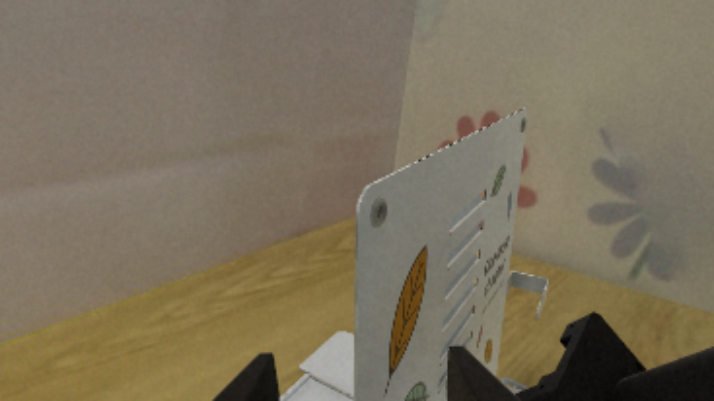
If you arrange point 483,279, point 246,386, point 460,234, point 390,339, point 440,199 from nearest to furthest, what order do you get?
point 246,386 → point 390,339 → point 440,199 → point 460,234 → point 483,279

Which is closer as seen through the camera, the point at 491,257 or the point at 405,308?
the point at 405,308

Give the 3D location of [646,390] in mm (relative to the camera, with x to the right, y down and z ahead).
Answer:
(109, 71, 194)

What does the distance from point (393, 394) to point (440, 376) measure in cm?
5.8

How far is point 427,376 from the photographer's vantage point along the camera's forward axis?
213mm

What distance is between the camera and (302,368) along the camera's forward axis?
1.207ft

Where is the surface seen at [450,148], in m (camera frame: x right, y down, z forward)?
(0.034, -0.019, 0.193)

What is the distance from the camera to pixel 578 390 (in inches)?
7.75

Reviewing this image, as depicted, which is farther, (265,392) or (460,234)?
(460,234)

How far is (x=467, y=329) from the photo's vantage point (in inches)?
10.38

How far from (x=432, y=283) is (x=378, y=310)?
4.9cm

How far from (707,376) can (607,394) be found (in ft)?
0.125

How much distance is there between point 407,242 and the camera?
170mm

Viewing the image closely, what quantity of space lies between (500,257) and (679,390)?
13.3 cm

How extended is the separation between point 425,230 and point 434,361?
0.069 m

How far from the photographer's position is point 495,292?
31.0 cm

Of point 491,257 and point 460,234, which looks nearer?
point 460,234

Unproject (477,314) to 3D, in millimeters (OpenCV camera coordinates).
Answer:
(65, 61, 278)

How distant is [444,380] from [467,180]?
0.310 feet

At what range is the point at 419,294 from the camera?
188mm

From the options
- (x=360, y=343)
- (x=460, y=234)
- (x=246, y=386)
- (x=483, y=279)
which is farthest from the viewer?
(x=483, y=279)

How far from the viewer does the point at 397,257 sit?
16.4 cm

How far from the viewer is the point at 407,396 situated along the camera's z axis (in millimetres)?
195
